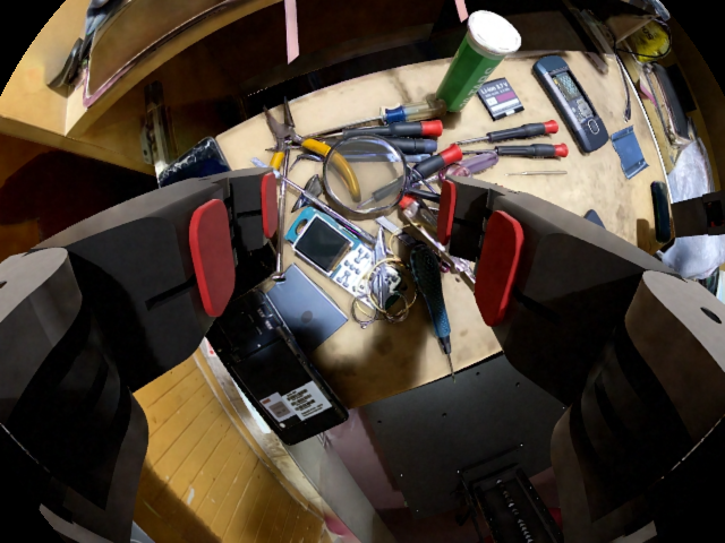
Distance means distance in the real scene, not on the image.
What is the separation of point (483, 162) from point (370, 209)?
10.4cm

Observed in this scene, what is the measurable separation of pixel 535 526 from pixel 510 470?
0.606 ft

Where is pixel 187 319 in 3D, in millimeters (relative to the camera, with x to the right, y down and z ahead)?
(-47, 13, 63)

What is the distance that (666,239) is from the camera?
0.703 feet

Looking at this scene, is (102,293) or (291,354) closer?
(102,293)

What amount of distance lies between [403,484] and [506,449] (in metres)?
0.291

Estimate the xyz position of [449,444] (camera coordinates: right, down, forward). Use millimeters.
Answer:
(210, 418, 559)

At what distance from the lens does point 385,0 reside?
1.522 feet

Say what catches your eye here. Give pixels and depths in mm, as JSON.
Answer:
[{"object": "opened black smartphone", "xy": [239, 317], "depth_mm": 211}, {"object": "magnifying glass", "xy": [377, 171], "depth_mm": 200}, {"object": "small phone circuit board", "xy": [329, 250], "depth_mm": 217}, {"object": "phone battery cover", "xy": [306, 326], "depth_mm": 233}, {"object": "yellow handled pliers", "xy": [287, 130], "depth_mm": 204}]

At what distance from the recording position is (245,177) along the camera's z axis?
11.6 cm

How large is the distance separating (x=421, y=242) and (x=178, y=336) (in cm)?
19.4

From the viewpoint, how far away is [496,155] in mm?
205

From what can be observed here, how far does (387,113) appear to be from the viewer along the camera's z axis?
0.200 m

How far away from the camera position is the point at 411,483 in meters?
0.576

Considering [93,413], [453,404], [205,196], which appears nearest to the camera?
[93,413]

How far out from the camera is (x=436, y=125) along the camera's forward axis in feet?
0.659

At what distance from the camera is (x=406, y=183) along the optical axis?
7.81 inches
